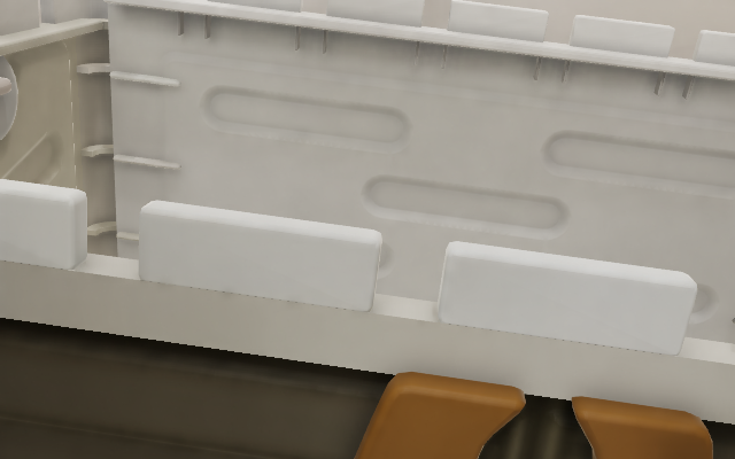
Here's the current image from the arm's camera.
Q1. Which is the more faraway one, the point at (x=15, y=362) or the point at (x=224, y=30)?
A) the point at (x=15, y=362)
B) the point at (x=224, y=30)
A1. B

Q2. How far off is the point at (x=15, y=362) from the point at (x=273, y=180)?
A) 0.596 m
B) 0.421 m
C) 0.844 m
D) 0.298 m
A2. D

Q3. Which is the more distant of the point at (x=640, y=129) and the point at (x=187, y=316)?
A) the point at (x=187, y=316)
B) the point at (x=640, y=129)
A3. B

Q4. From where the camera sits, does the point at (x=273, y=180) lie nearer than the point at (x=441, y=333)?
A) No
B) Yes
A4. A

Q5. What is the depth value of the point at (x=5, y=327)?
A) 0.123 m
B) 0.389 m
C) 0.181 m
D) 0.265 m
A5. C

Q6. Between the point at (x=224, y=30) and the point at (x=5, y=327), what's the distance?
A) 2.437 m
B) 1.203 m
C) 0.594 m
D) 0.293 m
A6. D

